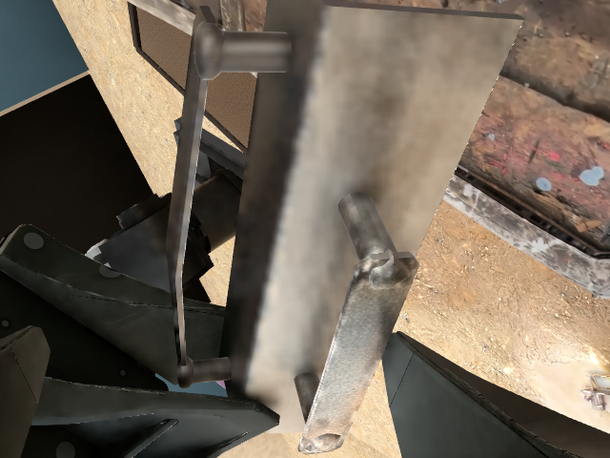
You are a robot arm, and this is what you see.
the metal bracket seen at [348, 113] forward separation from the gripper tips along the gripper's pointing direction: 1.7 centimeters
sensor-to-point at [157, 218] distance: 51.0 centimeters
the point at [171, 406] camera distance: 20.0 centimeters
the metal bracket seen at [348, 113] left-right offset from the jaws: 2.9 centimeters right
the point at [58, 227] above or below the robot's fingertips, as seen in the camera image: above
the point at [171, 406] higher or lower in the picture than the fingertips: lower
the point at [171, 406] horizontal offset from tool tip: 1.8 centimeters left
